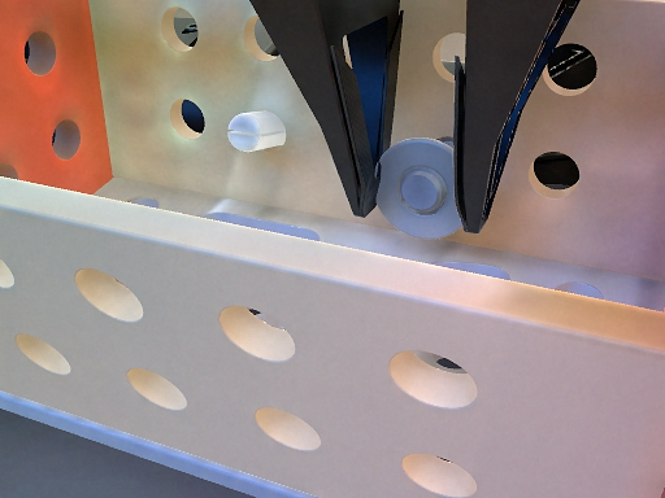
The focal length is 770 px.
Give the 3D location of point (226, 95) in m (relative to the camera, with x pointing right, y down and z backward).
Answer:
(-0.039, -0.057, -0.284)

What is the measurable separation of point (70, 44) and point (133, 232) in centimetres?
17.6

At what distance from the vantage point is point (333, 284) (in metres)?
0.12

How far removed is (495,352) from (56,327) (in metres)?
0.11

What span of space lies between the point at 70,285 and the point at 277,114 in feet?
0.44

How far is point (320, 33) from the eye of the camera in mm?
193

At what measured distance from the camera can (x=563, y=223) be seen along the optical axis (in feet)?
0.82

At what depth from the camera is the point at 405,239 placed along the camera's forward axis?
275 mm

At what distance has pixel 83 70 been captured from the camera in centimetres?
29.6

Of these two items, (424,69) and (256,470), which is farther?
(424,69)

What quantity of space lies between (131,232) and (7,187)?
0.111 feet

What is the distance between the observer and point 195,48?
0.28 meters

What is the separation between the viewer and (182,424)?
191mm

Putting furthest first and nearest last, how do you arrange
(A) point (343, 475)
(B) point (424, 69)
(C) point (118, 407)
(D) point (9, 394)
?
(B) point (424, 69)
(D) point (9, 394)
(C) point (118, 407)
(A) point (343, 475)

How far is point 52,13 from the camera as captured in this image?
27.6 cm

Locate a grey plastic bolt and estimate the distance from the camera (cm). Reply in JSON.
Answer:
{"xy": [413, 191], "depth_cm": 23.3}

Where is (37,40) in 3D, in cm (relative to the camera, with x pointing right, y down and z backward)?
(-10.9, -7.7, -28.2)

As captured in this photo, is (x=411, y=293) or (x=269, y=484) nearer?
(x=411, y=293)
